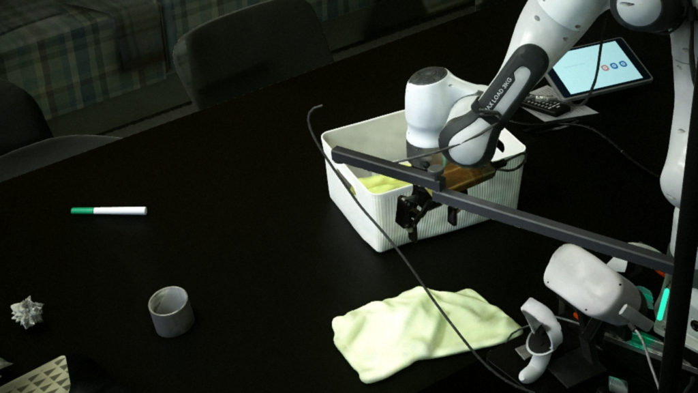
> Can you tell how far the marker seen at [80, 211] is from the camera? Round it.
281 centimetres.
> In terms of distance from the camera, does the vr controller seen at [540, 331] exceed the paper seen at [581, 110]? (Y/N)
N
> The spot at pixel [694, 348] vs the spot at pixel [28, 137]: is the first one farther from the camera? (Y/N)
N
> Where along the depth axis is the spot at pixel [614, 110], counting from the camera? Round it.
Somewhere near 309 centimetres.
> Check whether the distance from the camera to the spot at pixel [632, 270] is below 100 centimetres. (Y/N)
N
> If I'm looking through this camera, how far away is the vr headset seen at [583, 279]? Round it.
It's roughly 207 centimetres from the lens.
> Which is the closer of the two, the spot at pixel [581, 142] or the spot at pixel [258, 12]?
The spot at pixel [581, 142], it seems.
